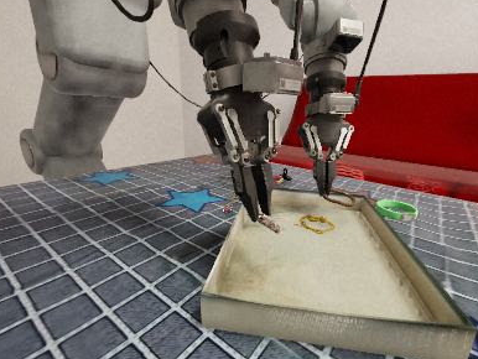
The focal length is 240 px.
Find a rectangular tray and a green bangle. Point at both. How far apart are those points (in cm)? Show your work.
Rectangular tray: pixel (356, 261), depth: about 29.4 cm
Green bangle: pixel (409, 208), depth: about 46.1 cm
Gap in the image plane: about 17.6 cm
Depth gap = 46.1 - 29.4 = 16.7 cm
Distance = sqrt(gap in the image plane^2 + depth gap^2) = sqrt(17.6^2 + 16.7^2) = 24.3 cm
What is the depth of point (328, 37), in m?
0.353
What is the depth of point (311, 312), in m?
0.180
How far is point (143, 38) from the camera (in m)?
0.597
